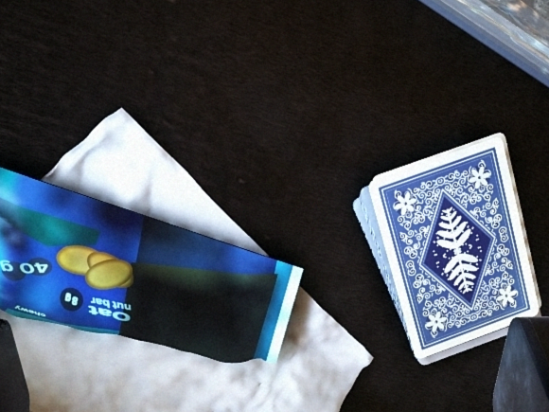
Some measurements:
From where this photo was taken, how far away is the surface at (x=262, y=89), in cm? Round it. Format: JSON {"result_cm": 31}
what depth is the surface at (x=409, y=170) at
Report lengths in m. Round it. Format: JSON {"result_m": 0.32}
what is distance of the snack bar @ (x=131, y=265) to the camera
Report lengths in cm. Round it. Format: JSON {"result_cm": 30}
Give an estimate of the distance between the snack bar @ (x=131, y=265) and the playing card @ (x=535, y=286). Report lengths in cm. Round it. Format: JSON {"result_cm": 19}
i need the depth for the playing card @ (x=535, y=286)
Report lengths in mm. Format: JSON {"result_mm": 342}
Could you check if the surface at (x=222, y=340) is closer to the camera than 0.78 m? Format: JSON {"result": true}
